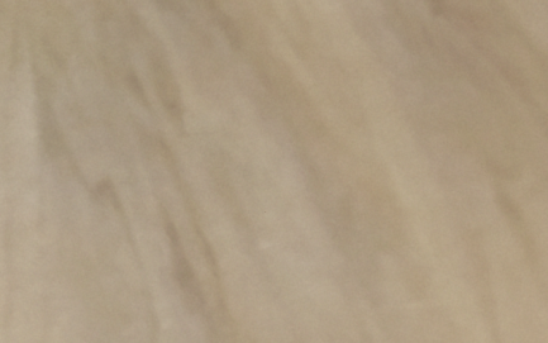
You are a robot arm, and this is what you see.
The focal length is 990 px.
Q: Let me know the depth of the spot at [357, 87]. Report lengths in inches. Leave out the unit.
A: 15.9
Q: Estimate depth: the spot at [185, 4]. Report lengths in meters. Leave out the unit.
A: 0.436
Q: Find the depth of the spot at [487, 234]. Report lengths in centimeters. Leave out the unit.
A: 35.5
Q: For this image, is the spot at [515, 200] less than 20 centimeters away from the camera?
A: No.
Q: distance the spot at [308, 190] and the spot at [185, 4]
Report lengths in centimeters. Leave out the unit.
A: 11.7
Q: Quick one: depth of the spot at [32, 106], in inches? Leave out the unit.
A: 15.3
